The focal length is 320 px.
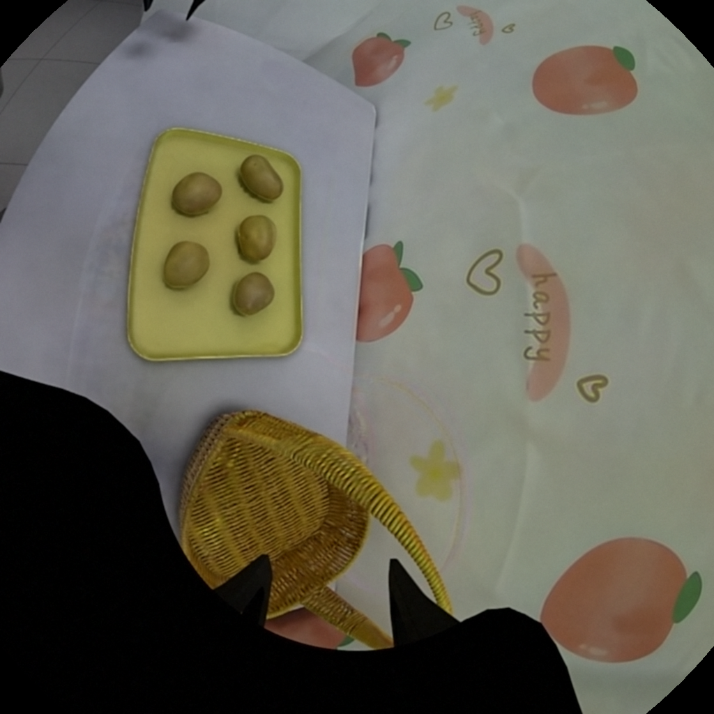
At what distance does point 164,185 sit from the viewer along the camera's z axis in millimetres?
296

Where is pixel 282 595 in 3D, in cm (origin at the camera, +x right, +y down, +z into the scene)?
(-9.3, 29.7, 30.8)

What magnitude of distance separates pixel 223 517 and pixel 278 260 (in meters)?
0.334

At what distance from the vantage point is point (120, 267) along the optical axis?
0.270 m

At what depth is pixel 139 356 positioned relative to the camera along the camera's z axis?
28.5 cm

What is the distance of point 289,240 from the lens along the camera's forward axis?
40.8cm

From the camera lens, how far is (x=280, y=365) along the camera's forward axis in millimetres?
397

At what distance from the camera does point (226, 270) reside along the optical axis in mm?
351

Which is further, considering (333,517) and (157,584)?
(333,517)

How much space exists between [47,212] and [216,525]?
1.376 feet

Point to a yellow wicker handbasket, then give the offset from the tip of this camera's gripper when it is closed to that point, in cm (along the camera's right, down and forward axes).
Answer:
(344,475), offset (0.4, -1.7, 7.1)

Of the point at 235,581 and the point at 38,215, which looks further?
the point at 38,215

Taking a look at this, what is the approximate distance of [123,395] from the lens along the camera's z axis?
0.271m

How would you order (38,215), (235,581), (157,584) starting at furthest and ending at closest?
(38,215) > (235,581) > (157,584)

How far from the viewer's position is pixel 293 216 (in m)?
0.411

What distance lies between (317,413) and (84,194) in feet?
1.372

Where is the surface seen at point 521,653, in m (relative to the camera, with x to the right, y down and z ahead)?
(0.008, 0.015, 0.009)

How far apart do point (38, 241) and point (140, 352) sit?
0.186m
